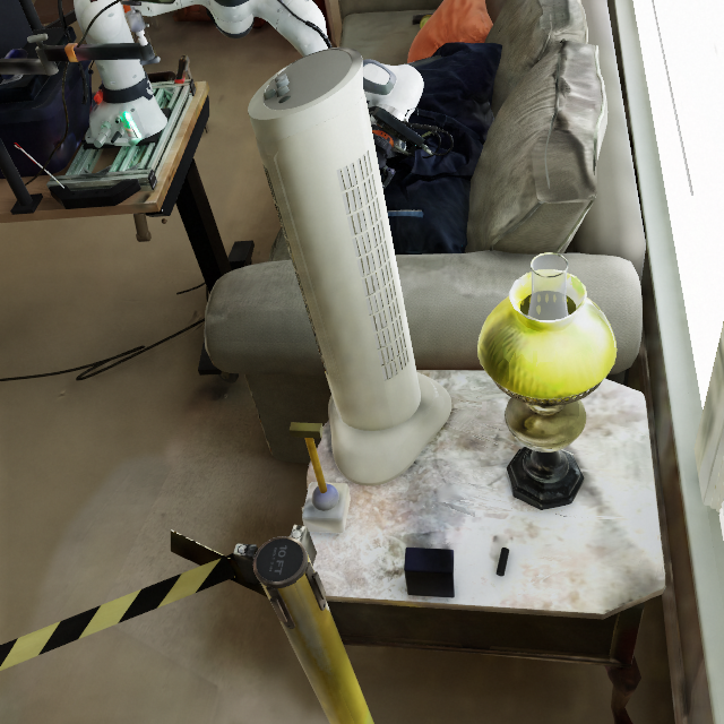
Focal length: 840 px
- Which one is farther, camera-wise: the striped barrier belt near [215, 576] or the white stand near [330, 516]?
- The white stand
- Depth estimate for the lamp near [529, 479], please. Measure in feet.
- 4.9 ft
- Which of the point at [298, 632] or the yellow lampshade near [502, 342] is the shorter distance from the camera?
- The point at [298, 632]
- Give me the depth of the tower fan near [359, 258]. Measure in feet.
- 4.2 ft
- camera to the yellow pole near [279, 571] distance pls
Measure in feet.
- 3.1 ft
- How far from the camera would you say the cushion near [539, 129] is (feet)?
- 6.0 ft
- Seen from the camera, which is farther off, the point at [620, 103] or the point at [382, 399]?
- The point at [620, 103]
